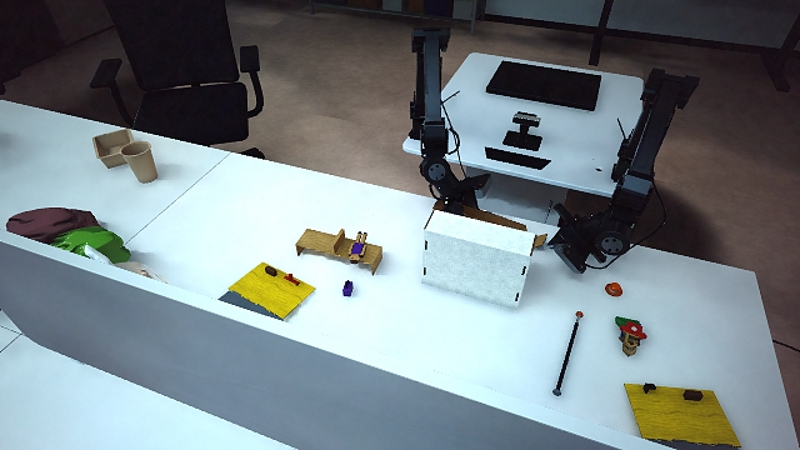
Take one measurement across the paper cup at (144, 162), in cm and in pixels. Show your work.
True size ≈ 11.5 cm
Opposite edges: (131, 142), (155, 179)
Size in the image = √((155 - 131)² + (179 - 142)²) = 44 px
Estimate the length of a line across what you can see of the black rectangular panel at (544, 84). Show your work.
True size ≈ 37.5 cm
Opposite edges: (494, 76), (598, 93)
Size in the image = √((598 - 494)² + (93 - 76)²) = 105 px
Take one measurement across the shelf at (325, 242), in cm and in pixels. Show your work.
True size ≈ 12.3 cm
Opposite edges: (297, 241), (351, 244)
Size in the image = √((351 - 297)² + (244 - 241)²) = 54 px
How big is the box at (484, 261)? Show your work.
True size ≈ 22.8 cm
Opposite edges: (422, 246), (527, 272)
Size in the image = √((527 - 422)² + (272 - 246)²) = 108 px
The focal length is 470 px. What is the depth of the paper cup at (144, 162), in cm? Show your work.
Distance = focal length × true size / size in the image = 470 × 11.5 / 44 = 122.8 cm
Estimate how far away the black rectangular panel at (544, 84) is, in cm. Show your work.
Distance = focal length × true size / size in the image = 470 × 37.5 / 105 = 167.9 cm
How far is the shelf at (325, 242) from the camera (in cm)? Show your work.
Distance = focal length × true size / size in the image = 470 × 12.3 / 54 = 107.1 cm
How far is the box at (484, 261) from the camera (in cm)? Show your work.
Distance = focal length × true size / size in the image = 470 × 22.8 / 108 = 99.2 cm
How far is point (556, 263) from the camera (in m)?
1.081
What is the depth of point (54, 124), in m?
1.548
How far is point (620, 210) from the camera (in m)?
0.924
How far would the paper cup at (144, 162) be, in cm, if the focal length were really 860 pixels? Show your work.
Distance = focal length × true size / size in the image = 860 × 11.5 / 44 = 224.8 cm
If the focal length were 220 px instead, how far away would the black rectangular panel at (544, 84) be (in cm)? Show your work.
Distance = focal length × true size / size in the image = 220 × 37.5 / 105 = 78.6 cm
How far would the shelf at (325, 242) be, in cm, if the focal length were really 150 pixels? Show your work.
Distance = focal length × true size / size in the image = 150 × 12.3 / 54 = 34.2 cm
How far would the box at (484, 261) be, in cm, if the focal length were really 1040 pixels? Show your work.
Distance = focal length × true size / size in the image = 1040 × 22.8 / 108 = 219.6 cm
